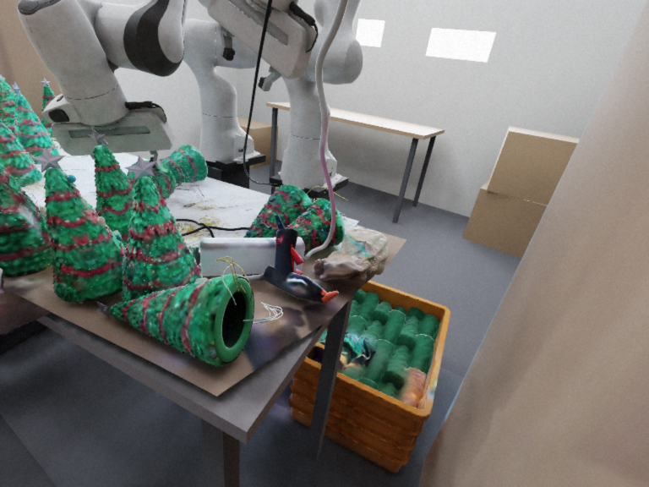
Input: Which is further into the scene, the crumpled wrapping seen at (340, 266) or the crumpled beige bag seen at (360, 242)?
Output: The crumpled beige bag is deeper.
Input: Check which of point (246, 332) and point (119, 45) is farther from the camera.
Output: Point (119, 45), by depth.
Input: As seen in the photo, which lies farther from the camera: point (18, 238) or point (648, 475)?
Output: Point (18, 238), I'd say.
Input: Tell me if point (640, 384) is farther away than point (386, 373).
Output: No
